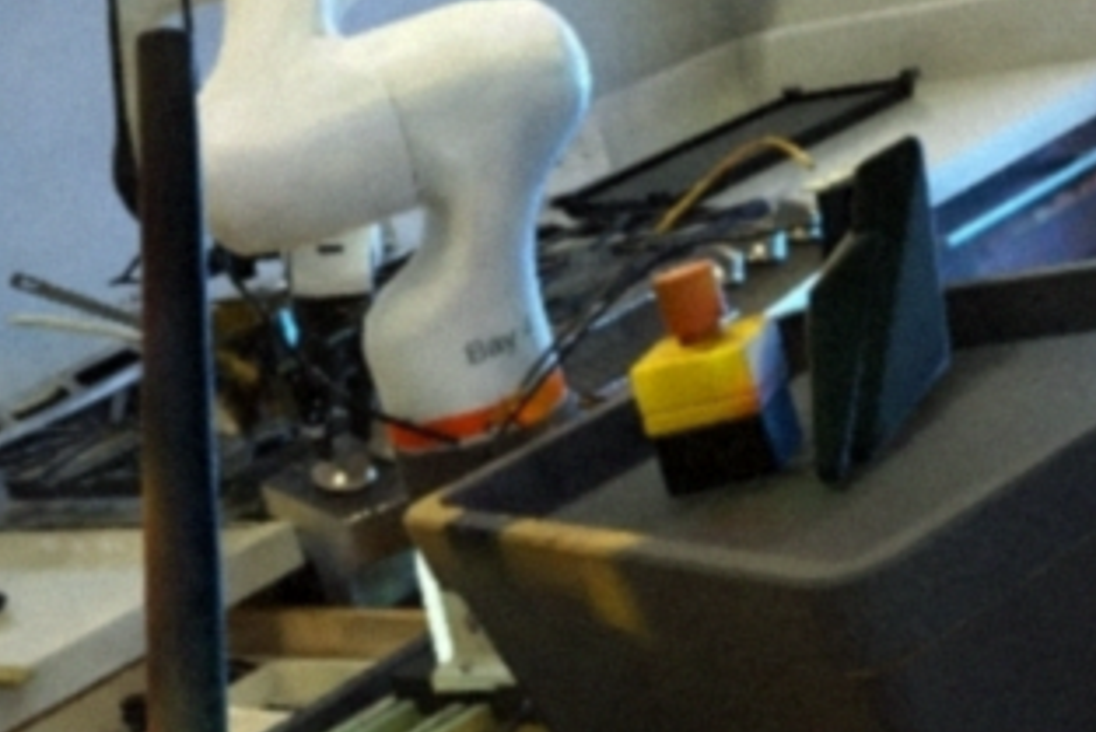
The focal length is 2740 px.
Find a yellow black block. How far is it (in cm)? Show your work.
Location: (702, 376)
Edge pixels: (686, 266), (734, 483)
Apparent size = √((734 − 686)² + (483 − 266)²) = 222 px
Real size ≈ 11.7 cm
Depth = focal length × real size ÷ apparent size = 2740 × 11.7 ÷ 222 = 144.4 cm
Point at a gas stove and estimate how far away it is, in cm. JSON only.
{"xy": [124, 401], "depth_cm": 282.6}
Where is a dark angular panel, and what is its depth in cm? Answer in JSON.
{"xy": [884, 334], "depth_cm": 145.1}
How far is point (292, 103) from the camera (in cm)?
159.5
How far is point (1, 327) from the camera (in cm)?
288.6
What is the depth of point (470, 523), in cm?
140.3
